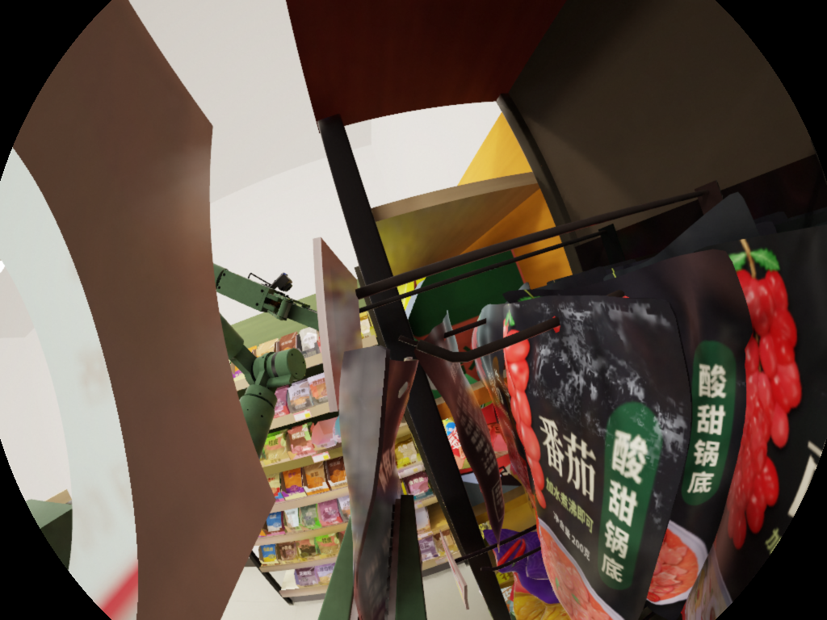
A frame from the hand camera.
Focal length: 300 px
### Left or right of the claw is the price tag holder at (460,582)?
I'm going with right.

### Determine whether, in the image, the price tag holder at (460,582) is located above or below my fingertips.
In the image, the price tag holder at (460,582) is below the fingertips.

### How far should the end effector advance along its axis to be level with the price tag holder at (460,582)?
60 millimetres forward.

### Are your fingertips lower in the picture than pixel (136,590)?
No.

